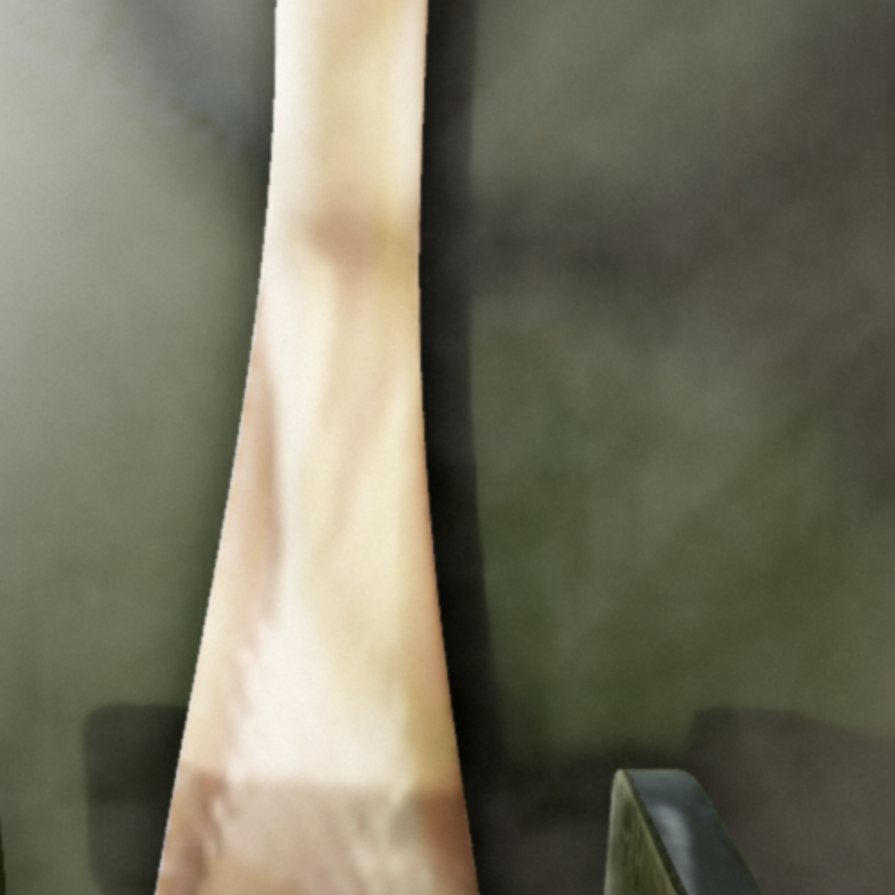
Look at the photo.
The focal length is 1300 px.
Lining up with the spot at (196, 293) — what's the left/right and up/down move for the gripper in m?
0.009 m left, 0.048 m up.

How far would the fingers have to move in a straight line to touch the spot at (780, 486) in m?
0.056 m.

Where is the spot at (114, 189) left-right relative to the gripper fingers, and how far in m?
0.017 m left.

how far is the spot at (196, 293) in front of gripper along the direction its pointing
Measure in m.
0.015 m.

What vertical offset, in the gripper frame, lies between the spot at (114, 189) and the gripper's approach axis in m?
0.057 m up.

How far is the spot at (114, 189) in front of your fingers, counting only the gripper's forward direction in m?
0.016 m.

